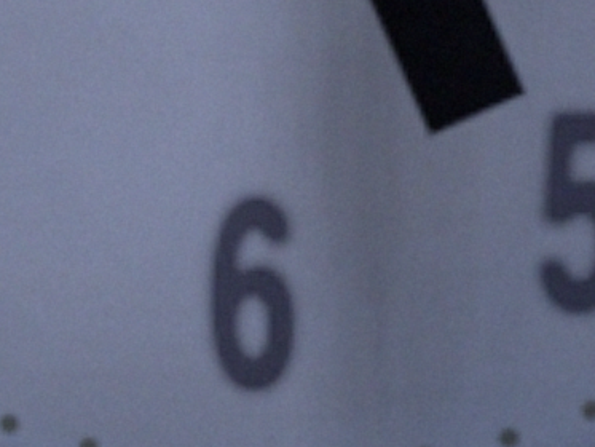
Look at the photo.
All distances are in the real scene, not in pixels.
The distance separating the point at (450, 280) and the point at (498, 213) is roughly 3 mm.
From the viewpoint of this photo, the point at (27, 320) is 52 mm away.
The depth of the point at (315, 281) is 52 mm.
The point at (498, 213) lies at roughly 52 mm from the camera.
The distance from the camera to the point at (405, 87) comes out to 51 mm.
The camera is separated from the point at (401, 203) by 52 mm.
